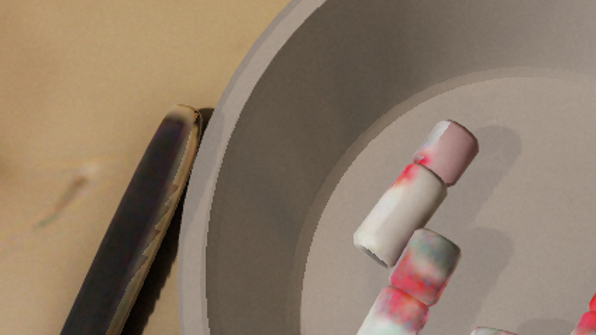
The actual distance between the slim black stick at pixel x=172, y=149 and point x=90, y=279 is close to 0.025m.
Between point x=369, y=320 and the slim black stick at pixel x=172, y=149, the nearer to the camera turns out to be point x=369, y=320.
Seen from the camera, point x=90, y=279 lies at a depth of 0.160m.
